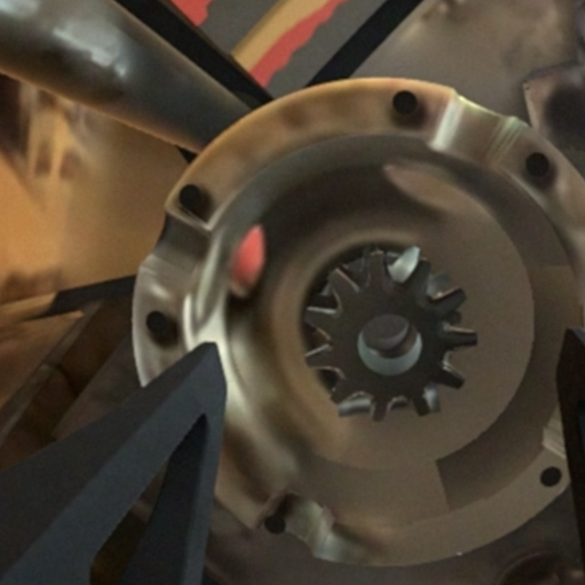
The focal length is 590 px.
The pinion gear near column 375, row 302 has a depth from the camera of 19.3 cm.
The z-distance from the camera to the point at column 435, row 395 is 21.6 cm.
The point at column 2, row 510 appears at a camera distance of 6.2 cm.
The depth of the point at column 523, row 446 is 19.0 cm.
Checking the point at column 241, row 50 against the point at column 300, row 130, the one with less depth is the point at column 300, row 130.
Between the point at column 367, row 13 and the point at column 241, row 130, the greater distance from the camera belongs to the point at column 367, row 13.
